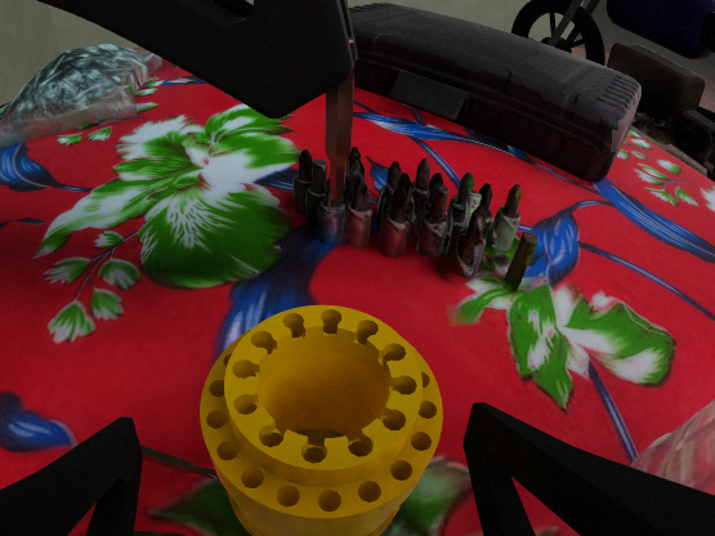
Tell me the distance from the viewpoint to the black plastic tool case at pixel (412, 59).
28.8 cm.
Straight-line distance, the spot at (213, 398) to the black plastic tool case at pixel (412, 59)?
About 26.5 cm, straight-line.
depth of the yellow tiered screwdriver bit holder at pixel (334, 450)
It's 7.7 cm away.
